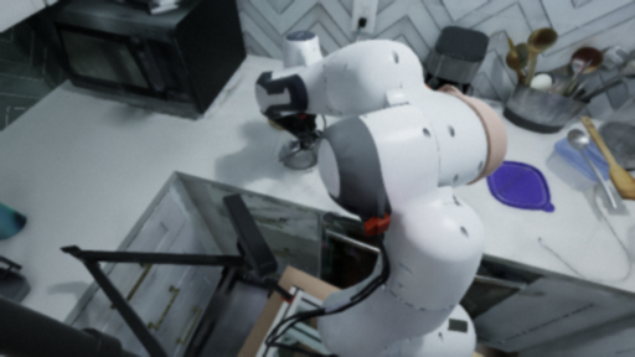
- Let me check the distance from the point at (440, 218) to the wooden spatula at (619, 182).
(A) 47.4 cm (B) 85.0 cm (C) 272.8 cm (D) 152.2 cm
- B
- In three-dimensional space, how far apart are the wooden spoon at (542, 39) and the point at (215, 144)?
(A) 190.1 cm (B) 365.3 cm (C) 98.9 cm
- C
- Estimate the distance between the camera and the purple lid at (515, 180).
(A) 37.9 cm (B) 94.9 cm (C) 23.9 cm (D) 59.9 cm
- B
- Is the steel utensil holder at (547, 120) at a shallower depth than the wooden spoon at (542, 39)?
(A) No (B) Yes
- A
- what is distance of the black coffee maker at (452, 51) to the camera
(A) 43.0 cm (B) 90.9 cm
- B
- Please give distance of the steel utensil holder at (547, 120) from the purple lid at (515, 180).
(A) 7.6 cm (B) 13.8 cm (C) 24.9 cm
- C
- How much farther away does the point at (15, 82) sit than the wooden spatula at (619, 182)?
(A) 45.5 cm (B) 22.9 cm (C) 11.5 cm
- B
